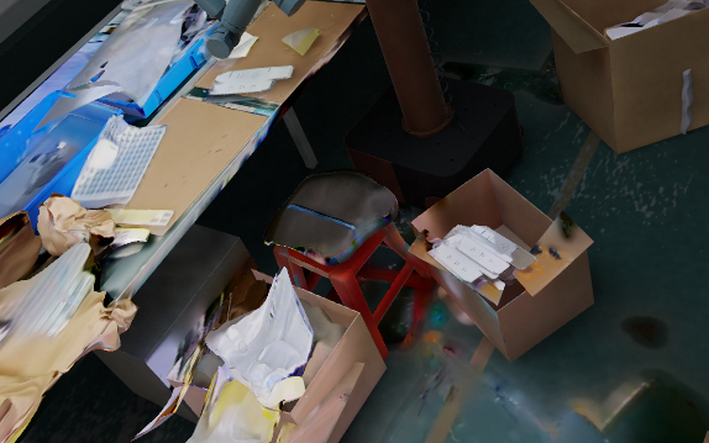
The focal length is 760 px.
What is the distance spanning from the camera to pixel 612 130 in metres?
2.73

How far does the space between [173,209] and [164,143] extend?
325 mm

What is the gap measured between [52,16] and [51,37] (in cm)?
19.3

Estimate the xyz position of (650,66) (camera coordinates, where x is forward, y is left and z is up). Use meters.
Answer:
(2.522, -0.979, 0.515)

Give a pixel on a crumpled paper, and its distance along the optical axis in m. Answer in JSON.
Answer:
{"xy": [73, 302], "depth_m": 2.024}

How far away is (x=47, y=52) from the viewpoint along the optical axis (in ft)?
10.21

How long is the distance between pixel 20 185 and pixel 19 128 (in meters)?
0.22

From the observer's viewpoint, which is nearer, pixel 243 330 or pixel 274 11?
pixel 243 330

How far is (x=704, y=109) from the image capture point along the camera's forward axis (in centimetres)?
269.1

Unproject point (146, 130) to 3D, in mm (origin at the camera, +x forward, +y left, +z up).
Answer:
(2489, 678, 298)

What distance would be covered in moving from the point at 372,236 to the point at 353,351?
357 mm

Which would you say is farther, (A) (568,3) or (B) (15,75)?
(B) (15,75)

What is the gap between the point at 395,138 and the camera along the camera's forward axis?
9.127 feet

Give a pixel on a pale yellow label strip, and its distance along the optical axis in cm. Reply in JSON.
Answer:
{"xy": [156, 216], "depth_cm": 217.4}

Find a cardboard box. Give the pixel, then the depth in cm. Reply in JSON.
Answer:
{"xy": [514, 226], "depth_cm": 263.4}

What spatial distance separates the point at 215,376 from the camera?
2186mm

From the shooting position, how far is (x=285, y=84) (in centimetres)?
242.9

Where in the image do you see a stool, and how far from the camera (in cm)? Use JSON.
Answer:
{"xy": [331, 227], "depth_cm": 228.6}

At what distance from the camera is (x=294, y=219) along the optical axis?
2.37 meters

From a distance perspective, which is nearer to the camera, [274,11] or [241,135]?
[241,135]

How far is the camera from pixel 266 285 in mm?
2441
